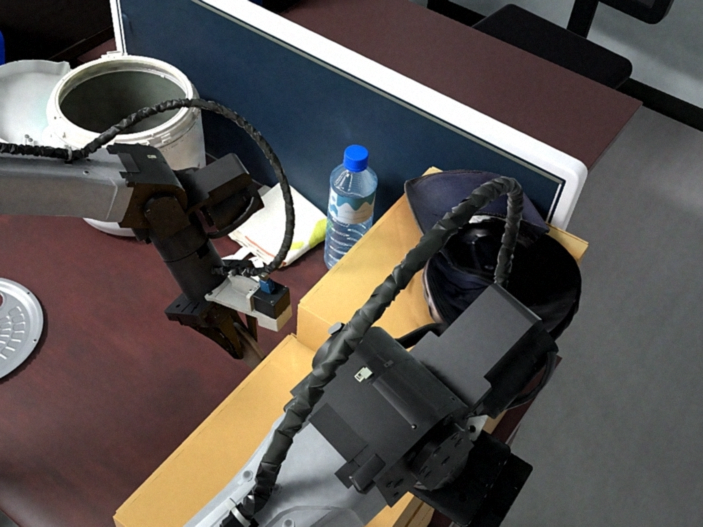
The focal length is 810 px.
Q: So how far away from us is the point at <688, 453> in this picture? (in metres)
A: 1.89
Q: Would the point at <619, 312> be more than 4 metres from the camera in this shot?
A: no
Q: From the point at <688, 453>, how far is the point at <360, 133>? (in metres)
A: 1.26
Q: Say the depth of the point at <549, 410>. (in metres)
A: 1.94
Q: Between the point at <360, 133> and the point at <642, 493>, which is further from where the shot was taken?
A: point at <642, 493>
